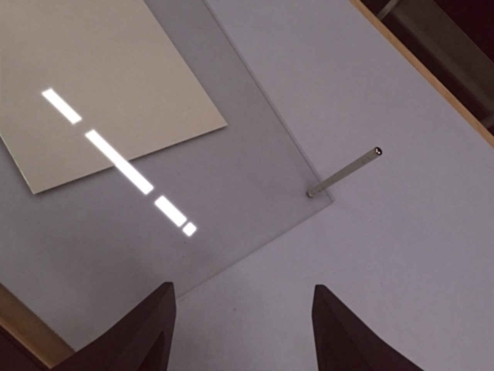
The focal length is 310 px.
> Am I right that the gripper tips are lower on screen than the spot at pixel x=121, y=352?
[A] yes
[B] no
B
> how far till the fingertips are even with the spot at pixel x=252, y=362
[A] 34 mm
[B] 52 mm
A
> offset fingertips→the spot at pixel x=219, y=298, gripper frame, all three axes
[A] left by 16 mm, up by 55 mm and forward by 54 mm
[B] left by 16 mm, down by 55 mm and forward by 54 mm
B
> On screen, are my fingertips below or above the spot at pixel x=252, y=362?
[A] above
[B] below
A
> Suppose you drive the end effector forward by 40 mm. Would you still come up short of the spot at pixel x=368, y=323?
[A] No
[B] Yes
B
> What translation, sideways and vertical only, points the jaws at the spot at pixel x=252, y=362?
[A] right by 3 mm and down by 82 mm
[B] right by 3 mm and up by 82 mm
A
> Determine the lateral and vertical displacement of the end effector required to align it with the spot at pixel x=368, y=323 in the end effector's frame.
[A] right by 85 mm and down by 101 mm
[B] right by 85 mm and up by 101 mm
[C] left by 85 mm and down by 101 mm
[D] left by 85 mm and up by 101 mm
A
